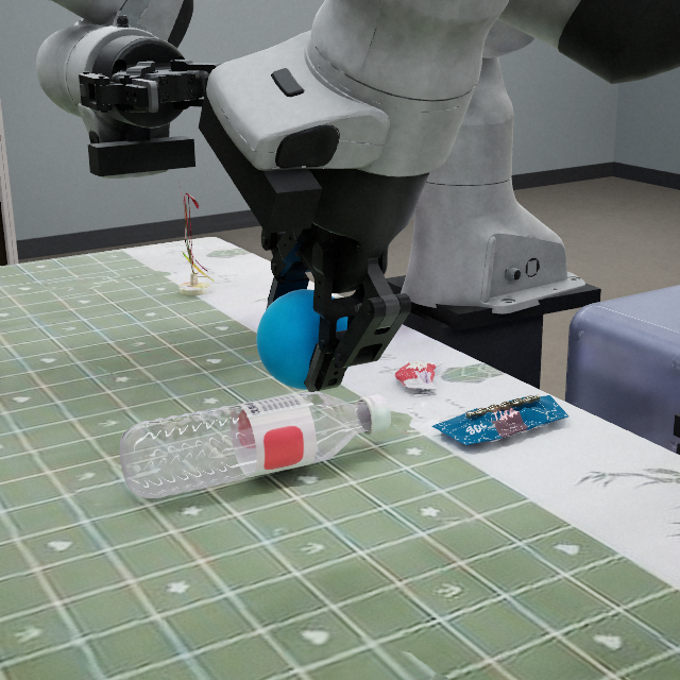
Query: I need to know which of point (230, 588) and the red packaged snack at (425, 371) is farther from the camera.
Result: The red packaged snack at (425, 371) sits farther back.
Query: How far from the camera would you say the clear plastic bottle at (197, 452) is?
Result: I'd estimate 32 in.
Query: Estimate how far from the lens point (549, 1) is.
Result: About 21 in from the camera.
